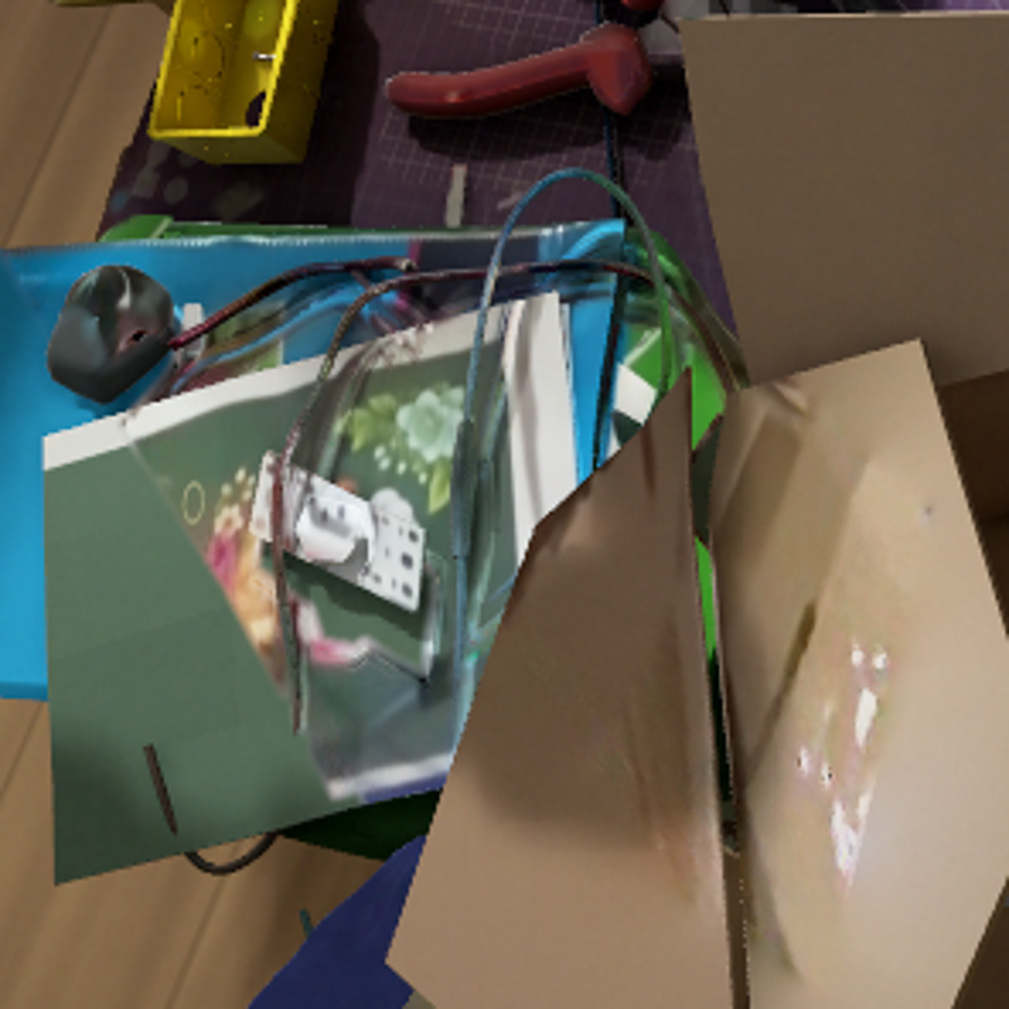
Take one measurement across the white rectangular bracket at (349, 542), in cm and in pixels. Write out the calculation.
Actual size ≈ 3.3 cm
Endpoints: (334, 575), (369, 504)
Size in the image = sqrt((369 - 334)^2 + (575 - 504)^2) = 79 px
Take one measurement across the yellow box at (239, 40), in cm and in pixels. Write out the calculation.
Actual size ≈ 7.3 cm
Endpoints: (170, 23), (325, 61)
Size in the image = sqrt((325 - 170)^2 + (61 - 23)^2) = 160 px
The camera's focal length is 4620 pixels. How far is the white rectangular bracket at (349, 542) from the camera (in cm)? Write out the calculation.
Distance from the camera = focal length * actual size / size in the image = 4620 * 3.3 / 79 = 193.0 cm
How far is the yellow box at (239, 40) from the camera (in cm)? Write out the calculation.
Distance from the camera = focal length * actual size / size in the image = 4620 * 7.3 / 160 = 210.8 cm
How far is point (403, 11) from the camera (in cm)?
211.3
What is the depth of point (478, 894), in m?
1.708
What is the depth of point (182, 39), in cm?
212.0
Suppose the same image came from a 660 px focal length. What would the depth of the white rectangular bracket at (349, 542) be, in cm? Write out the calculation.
Distance from the camera = focal length * actual size / size in the image = 660 * 3.3 / 79 = 27.6 cm
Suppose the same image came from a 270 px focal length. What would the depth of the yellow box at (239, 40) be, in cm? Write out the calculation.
Distance from the camera = focal length * actual size / size in the image = 270 * 7.3 / 160 = 12.3 cm
